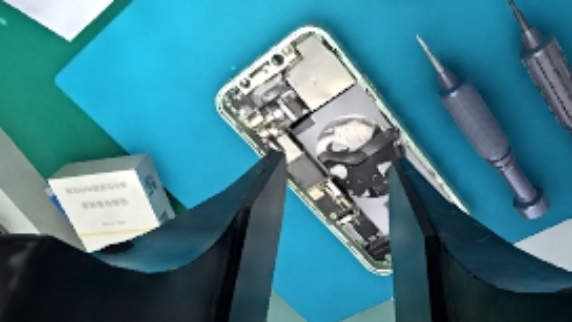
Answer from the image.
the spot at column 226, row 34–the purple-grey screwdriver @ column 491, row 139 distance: 13.5 cm
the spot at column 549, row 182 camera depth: 23.2 cm
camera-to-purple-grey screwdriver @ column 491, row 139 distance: 20.9 cm
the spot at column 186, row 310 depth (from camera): 6.8 cm
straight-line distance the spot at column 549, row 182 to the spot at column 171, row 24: 20.7 cm
